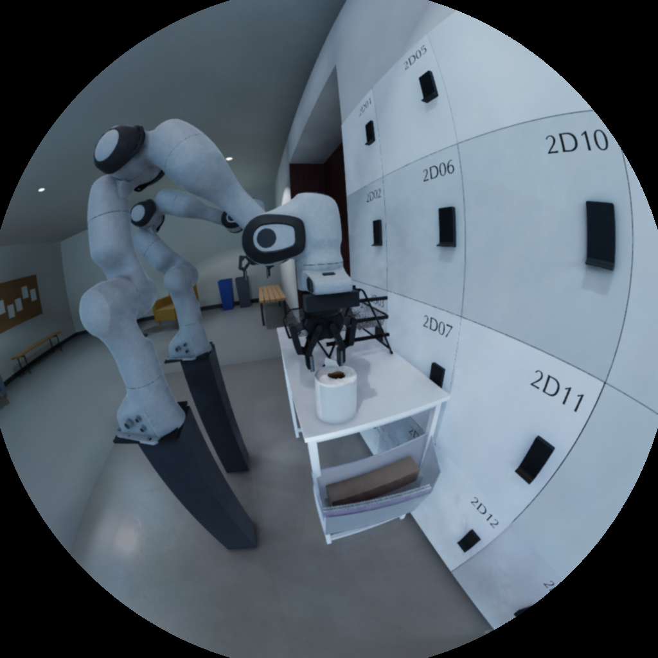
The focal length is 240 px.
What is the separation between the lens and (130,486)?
2.830ft

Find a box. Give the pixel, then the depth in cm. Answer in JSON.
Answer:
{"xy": [391, 475], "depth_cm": 56.9}

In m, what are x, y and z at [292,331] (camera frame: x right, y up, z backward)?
(-0.068, -0.005, -0.442)

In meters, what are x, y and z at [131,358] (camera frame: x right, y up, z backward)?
(-0.426, -0.063, -0.384)

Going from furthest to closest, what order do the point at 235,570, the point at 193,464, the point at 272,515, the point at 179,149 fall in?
the point at 272,515 → the point at 235,570 → the point at 193,464 → the point at 179,149

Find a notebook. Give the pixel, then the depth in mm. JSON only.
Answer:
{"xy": [355, 509], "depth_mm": 479}

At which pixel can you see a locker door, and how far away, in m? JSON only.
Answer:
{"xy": [552, 304], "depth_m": 0.281}

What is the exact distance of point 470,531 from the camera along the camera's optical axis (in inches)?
17.66

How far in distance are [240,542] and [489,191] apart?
4.640 ft

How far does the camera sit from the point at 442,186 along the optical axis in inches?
18.97

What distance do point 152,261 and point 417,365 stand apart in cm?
107.6

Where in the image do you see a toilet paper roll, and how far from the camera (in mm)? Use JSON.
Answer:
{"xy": [341, 394], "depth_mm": 489}

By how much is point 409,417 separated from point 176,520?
4.180 feet

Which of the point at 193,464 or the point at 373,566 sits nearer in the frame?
the point at 193,464

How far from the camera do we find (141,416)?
0.412 metres

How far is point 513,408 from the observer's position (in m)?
0.383

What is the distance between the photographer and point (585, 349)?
221 mm

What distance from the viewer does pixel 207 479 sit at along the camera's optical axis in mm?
538

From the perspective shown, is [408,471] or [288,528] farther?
[288,528]

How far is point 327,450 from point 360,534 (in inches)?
23.41

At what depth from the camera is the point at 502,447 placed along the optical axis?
1.319 feet
